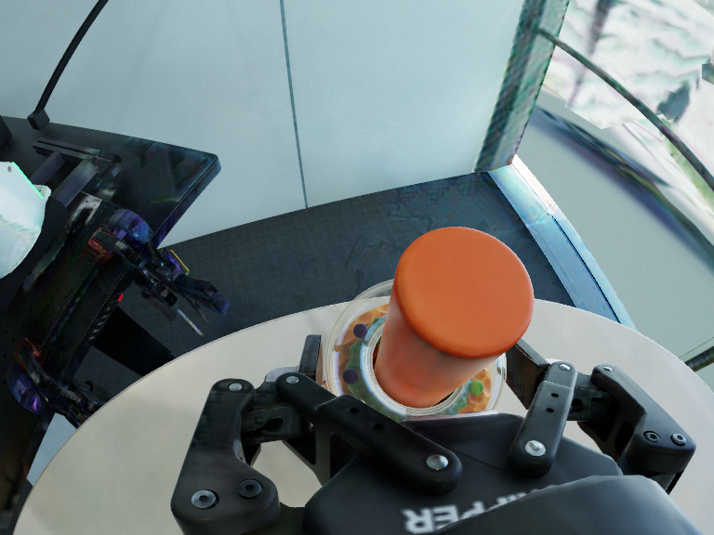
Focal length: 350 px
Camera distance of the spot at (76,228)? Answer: 38.9 centimeters
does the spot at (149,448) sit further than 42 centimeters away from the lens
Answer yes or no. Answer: No
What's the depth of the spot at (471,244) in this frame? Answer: 9.6 centimeters
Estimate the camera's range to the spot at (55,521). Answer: 17.0 centimeters
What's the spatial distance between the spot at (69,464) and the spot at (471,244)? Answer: 35.9 centimeters
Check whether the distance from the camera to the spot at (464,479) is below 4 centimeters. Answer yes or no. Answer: No
